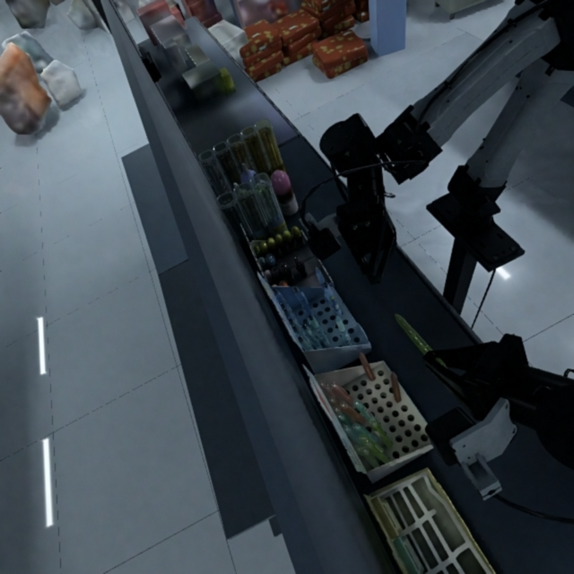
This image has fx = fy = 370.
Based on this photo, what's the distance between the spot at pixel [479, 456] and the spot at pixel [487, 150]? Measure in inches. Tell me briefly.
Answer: 19.9 inches
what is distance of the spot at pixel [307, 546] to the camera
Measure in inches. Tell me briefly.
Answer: 6.7 inches from the camera.
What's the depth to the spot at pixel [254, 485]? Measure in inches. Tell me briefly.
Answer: Maybe 35.0 inches.
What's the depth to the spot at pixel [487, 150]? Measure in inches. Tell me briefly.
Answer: The camera is 24.8 inches from the spot at pixel [487, 150].
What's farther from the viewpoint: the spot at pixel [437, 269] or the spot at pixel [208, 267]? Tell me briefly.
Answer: Farther: the spot at pixel [437, 269]
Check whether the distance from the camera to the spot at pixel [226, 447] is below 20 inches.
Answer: No
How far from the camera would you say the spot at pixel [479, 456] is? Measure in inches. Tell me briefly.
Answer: Approximately 13.6 inches.
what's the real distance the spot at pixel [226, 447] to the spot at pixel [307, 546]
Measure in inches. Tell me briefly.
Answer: About 33.5 inches, straight-line.
